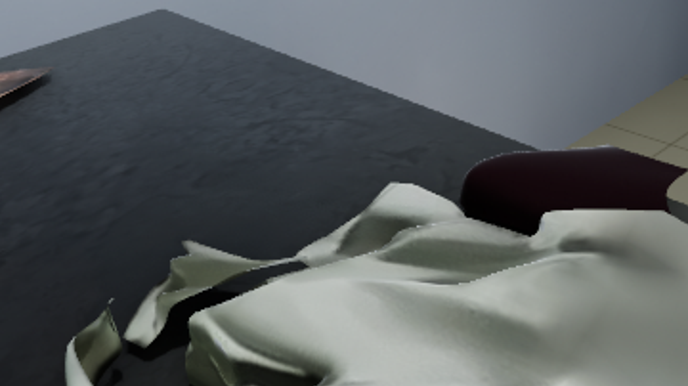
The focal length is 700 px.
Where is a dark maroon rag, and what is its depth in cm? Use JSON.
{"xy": [516, 184], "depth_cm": 24.2}
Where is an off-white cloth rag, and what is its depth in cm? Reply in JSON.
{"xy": [362, 371], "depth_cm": 17.3}
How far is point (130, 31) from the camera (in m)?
0.557
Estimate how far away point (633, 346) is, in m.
0.177
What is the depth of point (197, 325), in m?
0.205
